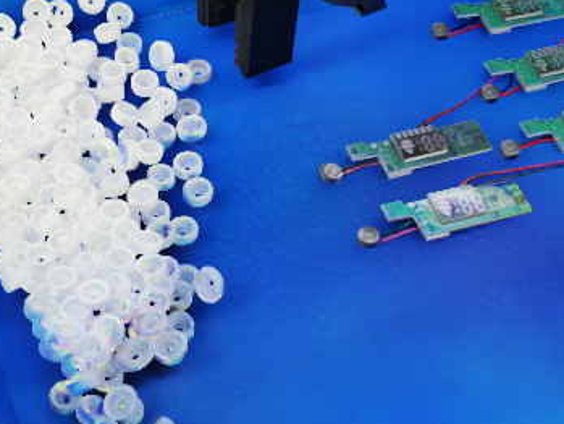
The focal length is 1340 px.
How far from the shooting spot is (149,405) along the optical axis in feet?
1.101

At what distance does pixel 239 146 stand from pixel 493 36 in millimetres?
93

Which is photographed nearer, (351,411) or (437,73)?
(351,411)

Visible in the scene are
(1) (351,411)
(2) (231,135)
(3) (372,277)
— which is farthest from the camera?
(2) (231,135)

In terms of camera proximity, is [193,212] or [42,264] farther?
[193,212]

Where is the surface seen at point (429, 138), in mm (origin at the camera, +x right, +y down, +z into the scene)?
(43, -22, 392)

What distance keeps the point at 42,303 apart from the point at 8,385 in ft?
0.073

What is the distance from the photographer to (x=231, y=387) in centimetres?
34.0

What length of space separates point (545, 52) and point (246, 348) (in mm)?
142

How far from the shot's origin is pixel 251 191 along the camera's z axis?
381mm

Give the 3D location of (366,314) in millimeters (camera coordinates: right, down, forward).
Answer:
(22, 27, 355)

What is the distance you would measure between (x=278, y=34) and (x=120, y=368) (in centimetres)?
11.4

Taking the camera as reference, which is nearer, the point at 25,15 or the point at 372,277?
the point at 372,277

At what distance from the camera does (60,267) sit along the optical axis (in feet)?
1.133

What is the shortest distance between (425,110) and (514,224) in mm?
49

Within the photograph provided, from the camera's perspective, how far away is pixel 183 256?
365mm

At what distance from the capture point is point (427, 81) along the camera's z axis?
410 mm

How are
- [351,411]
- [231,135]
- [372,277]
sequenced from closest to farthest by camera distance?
[351,411] < [372,277] < [231,135]

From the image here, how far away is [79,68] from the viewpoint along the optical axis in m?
0.400

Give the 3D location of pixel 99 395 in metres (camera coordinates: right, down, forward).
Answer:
(-0.046, 0.046, 0.337)

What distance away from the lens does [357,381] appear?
13.45 inches

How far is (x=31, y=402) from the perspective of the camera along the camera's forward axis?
336 millimetres

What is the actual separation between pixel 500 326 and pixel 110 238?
4.15 inches
